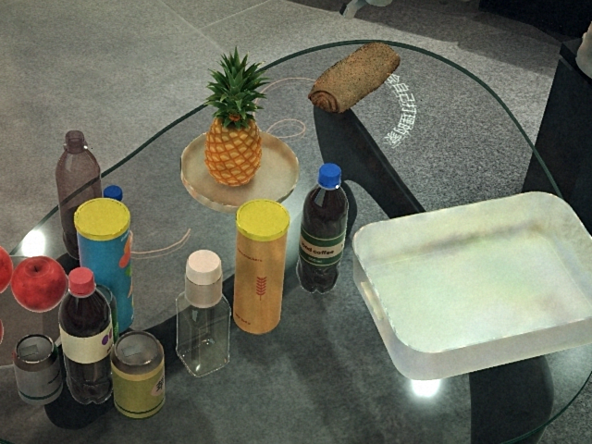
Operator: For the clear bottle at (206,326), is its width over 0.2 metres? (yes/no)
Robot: No.
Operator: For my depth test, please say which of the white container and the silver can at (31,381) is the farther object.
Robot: The white container.
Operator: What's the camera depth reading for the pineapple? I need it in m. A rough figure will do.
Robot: 1.7 metres.
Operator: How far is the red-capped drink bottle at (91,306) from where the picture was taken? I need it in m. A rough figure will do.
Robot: 1.3 metres.
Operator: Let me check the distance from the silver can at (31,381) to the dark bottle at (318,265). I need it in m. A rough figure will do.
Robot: 0.4 metres.
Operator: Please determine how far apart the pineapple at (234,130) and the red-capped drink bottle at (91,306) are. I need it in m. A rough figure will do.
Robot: 0.5 metres.
